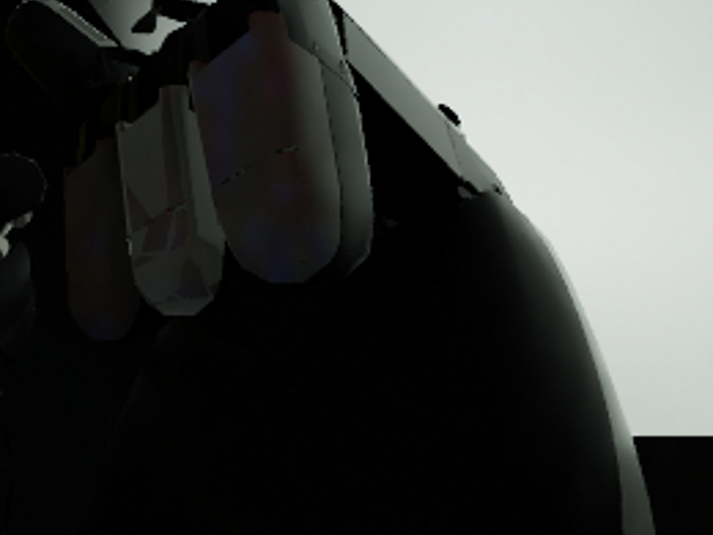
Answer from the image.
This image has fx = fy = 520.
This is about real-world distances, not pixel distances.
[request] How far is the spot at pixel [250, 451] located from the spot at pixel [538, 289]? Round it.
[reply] 5 centimetres
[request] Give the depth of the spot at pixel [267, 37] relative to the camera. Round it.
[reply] 6 centimetres
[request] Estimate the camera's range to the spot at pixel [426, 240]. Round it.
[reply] 9 centimetres
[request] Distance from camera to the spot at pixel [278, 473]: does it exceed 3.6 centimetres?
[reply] yes
